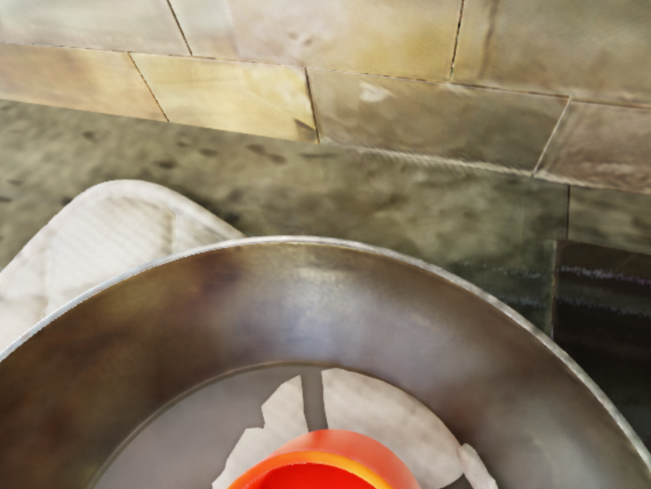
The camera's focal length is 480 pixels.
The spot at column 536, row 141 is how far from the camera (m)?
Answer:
0.179
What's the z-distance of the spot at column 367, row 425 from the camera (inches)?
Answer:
6.0
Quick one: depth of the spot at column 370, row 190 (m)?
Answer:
0.206
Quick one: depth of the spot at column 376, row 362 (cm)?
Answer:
15.9
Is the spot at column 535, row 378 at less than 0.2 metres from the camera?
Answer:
yes
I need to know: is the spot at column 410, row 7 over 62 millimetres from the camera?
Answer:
yes
